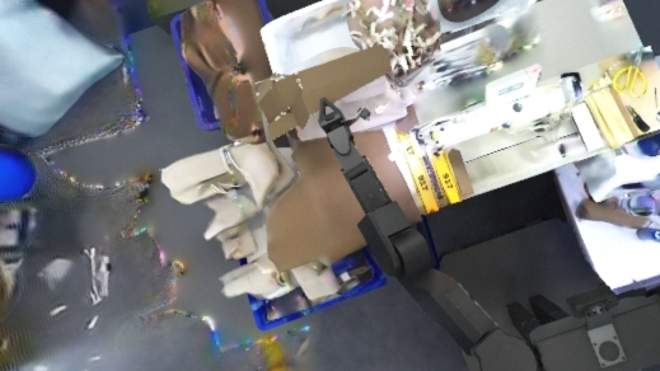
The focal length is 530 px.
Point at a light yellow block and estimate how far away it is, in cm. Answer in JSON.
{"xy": [618, 128], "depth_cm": 167.5}
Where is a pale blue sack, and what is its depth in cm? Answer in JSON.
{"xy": [42, 60], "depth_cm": 261.1}
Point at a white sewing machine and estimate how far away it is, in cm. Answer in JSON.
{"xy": [504, 95], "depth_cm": 153.1}
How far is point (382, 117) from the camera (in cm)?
175.9
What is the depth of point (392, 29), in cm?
176.5
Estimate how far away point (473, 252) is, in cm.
217.7
